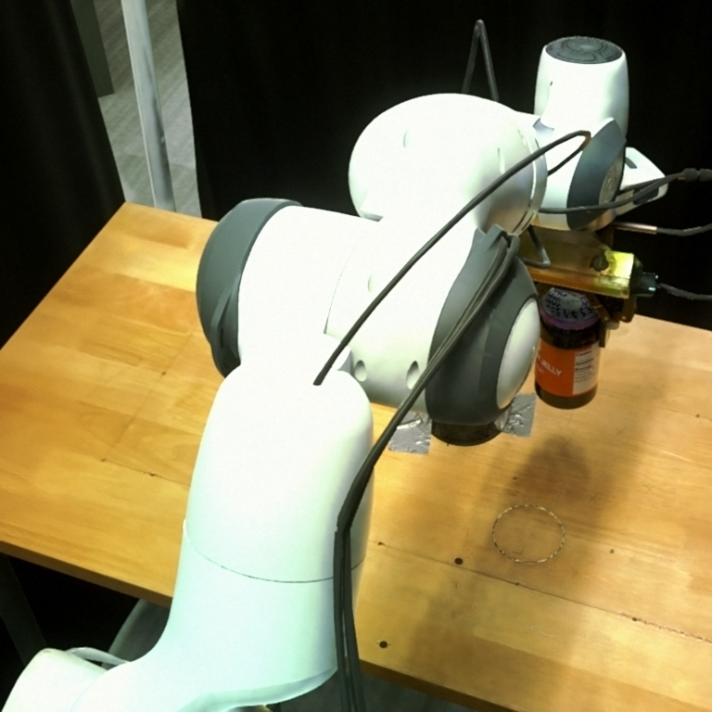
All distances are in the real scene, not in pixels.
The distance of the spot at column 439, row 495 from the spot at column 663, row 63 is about 67.9 centimeters.
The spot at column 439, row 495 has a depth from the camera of 142.6 centimeters.
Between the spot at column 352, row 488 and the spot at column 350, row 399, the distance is 5.0 centimeters.
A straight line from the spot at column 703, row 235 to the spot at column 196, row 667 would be 129.9 centimeters long.
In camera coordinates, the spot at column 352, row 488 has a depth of 67.3 centimeters.
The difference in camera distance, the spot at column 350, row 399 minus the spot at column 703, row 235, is -112.5 centimeters.
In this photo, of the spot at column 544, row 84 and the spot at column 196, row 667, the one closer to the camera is the spot at column 196, row 667.
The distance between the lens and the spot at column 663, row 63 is 166.1 centimeters.
